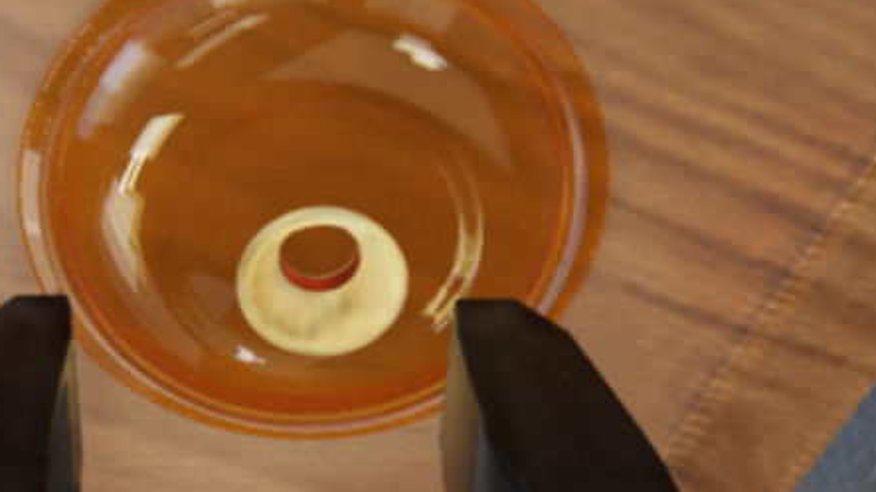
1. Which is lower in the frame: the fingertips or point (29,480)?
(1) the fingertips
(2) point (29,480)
2
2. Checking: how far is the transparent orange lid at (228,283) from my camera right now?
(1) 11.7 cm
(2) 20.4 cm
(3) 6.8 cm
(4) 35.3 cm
2
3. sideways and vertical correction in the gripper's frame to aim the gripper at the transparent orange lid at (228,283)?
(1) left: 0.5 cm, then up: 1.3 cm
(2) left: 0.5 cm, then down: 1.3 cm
2
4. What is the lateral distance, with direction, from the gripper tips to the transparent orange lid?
Left: 0.5 cm
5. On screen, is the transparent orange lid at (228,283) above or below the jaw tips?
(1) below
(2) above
2
